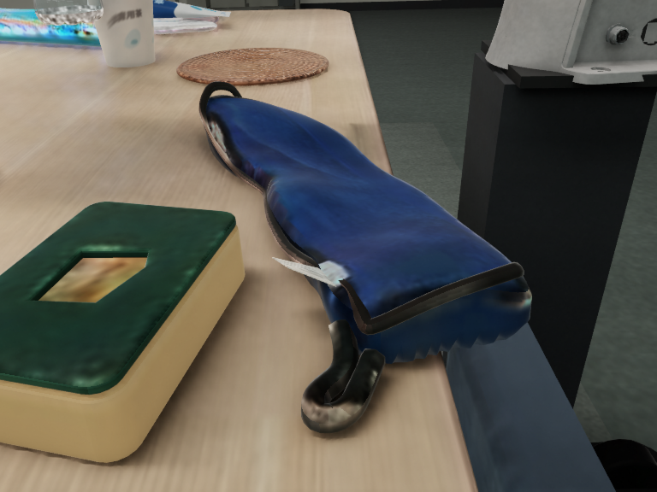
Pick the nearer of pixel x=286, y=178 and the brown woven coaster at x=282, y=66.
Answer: Pixel x=286, y=178.
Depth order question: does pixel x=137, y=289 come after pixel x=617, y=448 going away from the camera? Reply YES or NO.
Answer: NO.
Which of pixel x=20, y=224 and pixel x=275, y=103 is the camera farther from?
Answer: Pixel x=275, y=103.
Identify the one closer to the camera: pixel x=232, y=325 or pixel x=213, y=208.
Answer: Pixel x=232, y=325.
